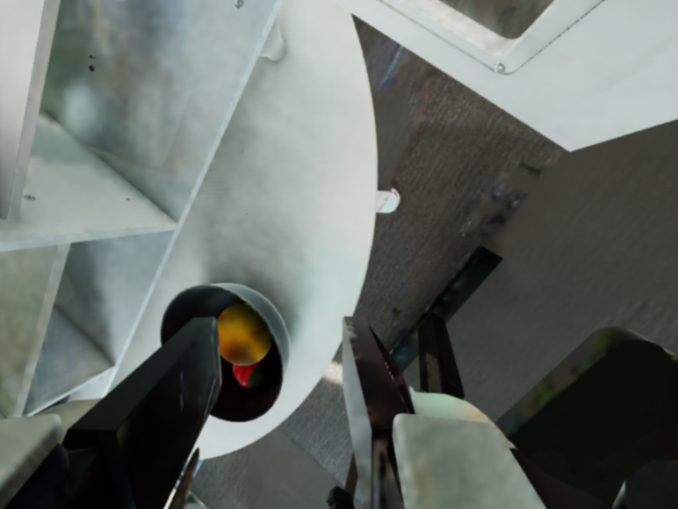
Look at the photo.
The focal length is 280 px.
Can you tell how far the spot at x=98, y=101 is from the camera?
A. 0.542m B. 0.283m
B.
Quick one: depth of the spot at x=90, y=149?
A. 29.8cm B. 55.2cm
A.
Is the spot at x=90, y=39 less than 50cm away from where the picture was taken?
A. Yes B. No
A.
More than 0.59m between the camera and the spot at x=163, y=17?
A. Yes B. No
B.
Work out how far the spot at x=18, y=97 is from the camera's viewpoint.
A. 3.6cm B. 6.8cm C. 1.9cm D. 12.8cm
D.
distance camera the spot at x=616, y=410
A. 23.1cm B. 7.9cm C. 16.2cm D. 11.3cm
A.
